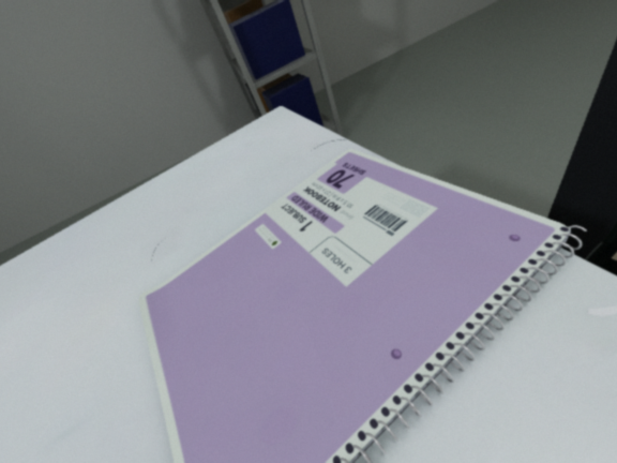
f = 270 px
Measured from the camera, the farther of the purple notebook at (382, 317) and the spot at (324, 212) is the spot at (324, 212).
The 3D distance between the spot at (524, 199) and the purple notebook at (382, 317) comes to 1.208 meters.
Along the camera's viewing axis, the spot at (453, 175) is 1.285 meters out.
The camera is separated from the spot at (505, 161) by 1.244 meters.
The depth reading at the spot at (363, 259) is 0.201 meters.
